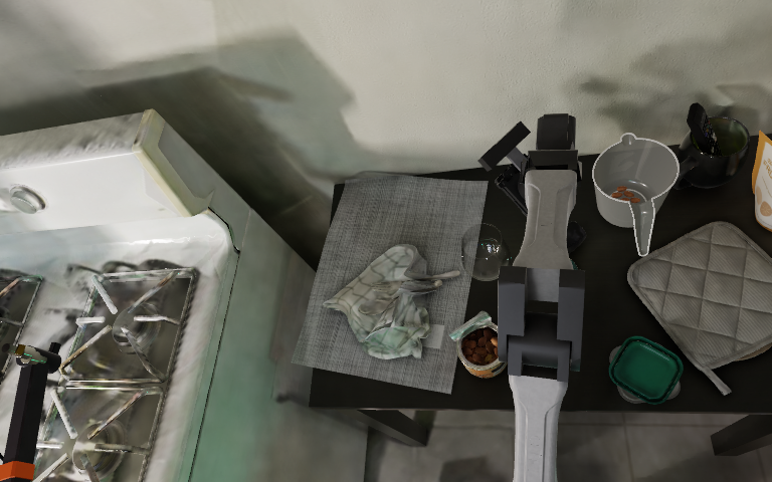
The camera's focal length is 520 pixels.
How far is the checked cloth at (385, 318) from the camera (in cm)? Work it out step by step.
Physical size ≈ 18.3 cm
Opposite edges: (359, 341), (432, 280)
Size in pixels = sqrt((432 - 359)^2 + (341 - 280)^2) = 95 px
Depth = focal length * physical size / size in pixels = 520 * 18.3 / 95 = 100.2 cm
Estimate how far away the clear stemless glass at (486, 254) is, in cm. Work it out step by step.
Physical size ≈ 10.7 cm
Opposite edges: (486, 222), (486, 280)
Size in pixels = 280 - 222 = 58 px
Depth = focal length * physical size / size in pixels = 520 * 10.7 / 58 = 95.9 cm
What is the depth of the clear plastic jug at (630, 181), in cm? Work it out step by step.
Physical size ≈ 15.9 cm
Opposite edges: (614, 224), (648, 138)
Size in pixels = sqrt((648 - 614)^2 + (224 - 138)^2) = 92 px
Depth = focal length * physical size / size in pixels = 520 * 15.9 / 92 = 89.9 cm
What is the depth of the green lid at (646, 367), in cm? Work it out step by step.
Physical size ≈ 9.1 cm
Opposite edges: (631, 394), (659, 345)
Size in pixels = sqrt((659 - 631)^2 + (394 - 345)^2) = 56 px
Depth = focal length * physical size / size in pixels = 520 * 9.1 / 56 = 84.5 cm
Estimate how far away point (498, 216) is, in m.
1.048
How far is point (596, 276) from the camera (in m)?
0.937
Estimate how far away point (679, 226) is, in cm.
93.6
